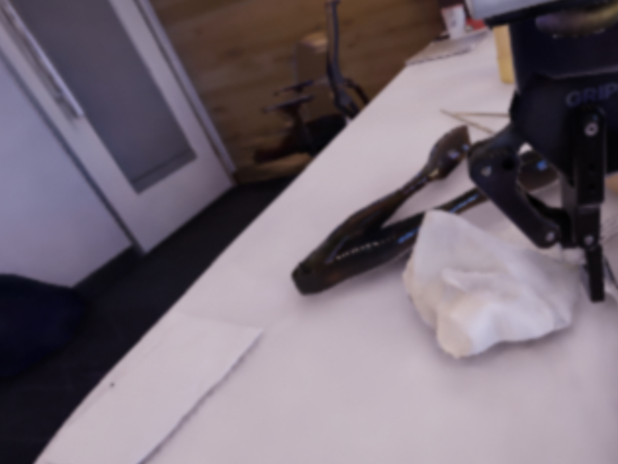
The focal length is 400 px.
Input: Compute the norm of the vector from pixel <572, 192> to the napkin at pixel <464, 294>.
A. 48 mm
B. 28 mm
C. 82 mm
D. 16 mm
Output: C
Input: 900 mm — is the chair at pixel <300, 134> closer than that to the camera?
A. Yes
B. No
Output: B
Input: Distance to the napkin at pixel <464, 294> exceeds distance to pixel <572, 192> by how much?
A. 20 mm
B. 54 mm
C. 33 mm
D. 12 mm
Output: B
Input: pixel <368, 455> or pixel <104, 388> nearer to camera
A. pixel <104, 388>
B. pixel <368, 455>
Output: B
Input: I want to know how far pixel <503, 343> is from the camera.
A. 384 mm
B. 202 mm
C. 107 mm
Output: B
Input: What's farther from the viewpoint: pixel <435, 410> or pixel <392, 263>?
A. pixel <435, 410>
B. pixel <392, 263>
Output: B
